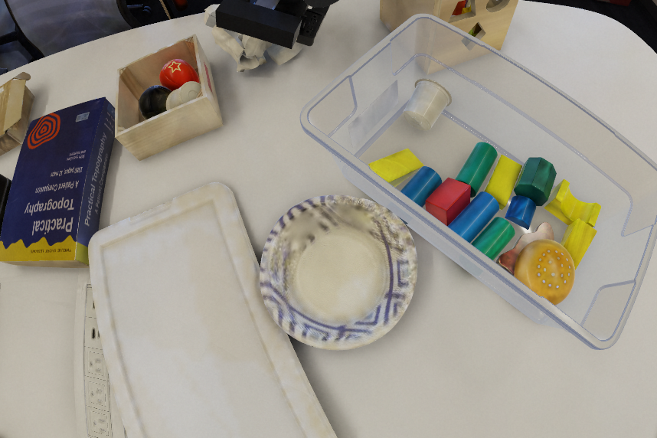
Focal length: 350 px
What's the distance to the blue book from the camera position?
350 mm
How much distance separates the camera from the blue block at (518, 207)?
352 mm
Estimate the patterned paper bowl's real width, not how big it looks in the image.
145 mm
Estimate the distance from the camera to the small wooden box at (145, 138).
396 mm
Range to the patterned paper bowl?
339 mm
